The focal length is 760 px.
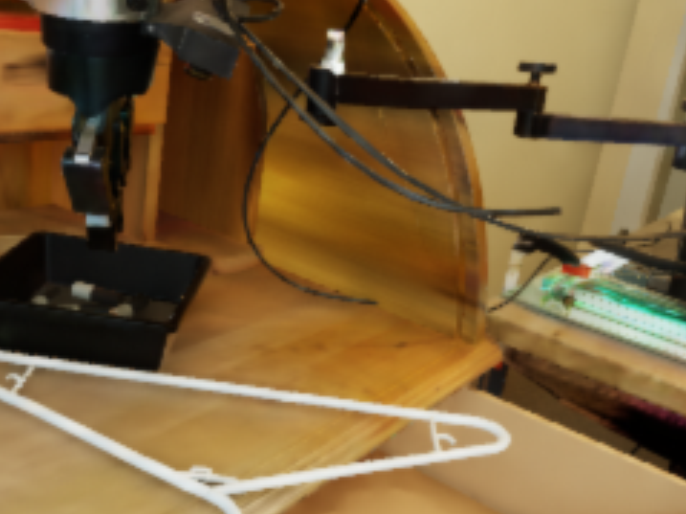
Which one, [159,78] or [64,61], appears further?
[159,78]

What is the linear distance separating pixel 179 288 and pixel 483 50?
4.566ft

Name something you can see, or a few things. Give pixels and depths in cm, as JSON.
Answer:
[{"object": "black plastic tray", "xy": [90, 337], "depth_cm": 58.8}]

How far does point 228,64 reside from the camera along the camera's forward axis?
1.561 ft

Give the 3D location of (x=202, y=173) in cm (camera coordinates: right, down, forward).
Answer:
(-16.9, -10.0, 90.4)

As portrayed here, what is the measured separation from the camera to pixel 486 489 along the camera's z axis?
77.2 cm

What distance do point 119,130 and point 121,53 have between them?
6.2 centimetres

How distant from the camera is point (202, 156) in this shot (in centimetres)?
89.9

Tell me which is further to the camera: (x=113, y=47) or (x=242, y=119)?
(x=242, y=119)

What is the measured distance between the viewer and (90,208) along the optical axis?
533mm

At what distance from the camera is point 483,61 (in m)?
1.93

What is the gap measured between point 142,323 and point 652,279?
0.71 meters

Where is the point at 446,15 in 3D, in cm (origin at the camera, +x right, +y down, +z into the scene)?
(23.0, -54.3, 170.4)

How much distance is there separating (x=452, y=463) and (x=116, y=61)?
519 millimetres

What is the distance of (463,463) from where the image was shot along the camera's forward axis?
78.2 cm

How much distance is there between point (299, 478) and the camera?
495 mm

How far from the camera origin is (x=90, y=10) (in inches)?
18.49
